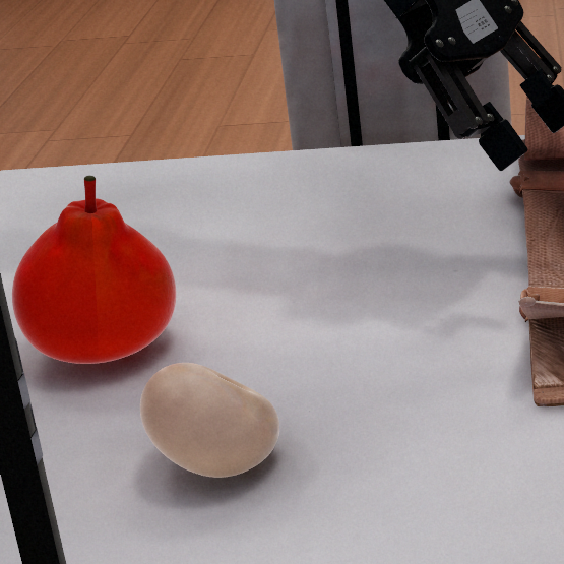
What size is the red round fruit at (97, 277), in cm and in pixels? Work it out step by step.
Actual size: about 8.0 cm
Endpoints: (27, 340), (144, 236)
Size in pixels = sqrt((144 - 27)^2 + (340 - 236)^2) = 157 px
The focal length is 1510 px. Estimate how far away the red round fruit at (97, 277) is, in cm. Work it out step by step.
Distance = focal length * actual size / size in pixels = 1510 * 8.0 / 157 = 76.9 cm
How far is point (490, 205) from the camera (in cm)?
95.3
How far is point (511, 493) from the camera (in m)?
0.655
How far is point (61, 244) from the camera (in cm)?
77.1
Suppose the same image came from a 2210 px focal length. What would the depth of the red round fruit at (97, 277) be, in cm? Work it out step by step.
Distance = focal length * actual size / size in pixels = 2210 * 8.0 / 157 = 112.6 cm
